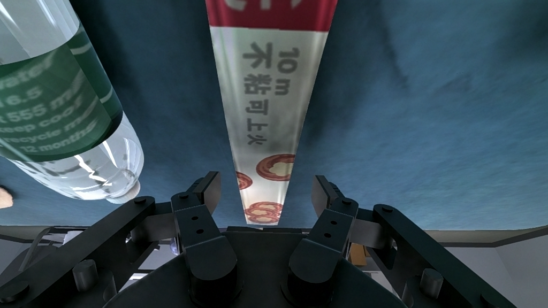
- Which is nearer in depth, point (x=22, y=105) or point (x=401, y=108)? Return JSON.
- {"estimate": "point (x=22, y=105)"}
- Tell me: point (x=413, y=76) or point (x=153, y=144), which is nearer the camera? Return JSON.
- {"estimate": "point (x=413, y=76)"}
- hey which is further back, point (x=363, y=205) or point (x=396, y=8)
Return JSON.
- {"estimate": "point (x=363, y=205)"}
